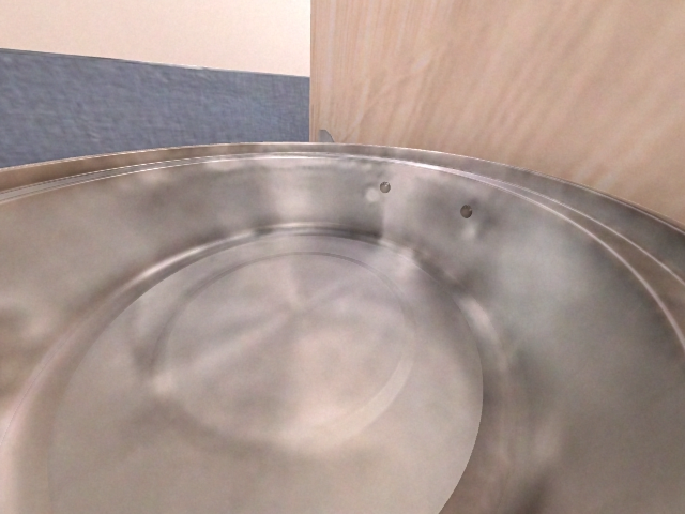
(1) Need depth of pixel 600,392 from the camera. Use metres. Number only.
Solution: 0.023
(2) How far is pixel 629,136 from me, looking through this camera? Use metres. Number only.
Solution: 0.067
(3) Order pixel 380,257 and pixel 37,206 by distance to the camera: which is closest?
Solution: pixel 37,206
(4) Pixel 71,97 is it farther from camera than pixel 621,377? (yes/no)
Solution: yes
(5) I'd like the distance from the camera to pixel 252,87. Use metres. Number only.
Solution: 0.207
